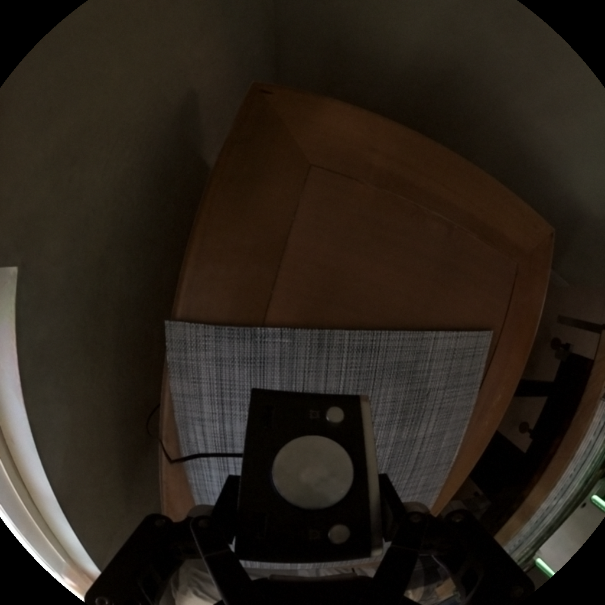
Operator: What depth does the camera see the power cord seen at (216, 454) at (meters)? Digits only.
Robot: 0.152
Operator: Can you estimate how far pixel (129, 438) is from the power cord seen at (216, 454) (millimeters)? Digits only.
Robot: 263
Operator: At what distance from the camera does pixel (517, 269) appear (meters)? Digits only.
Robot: 0.221
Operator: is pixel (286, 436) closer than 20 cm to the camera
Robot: Yes
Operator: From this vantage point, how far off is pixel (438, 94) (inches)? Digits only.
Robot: 13.1
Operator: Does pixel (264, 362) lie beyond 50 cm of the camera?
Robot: No
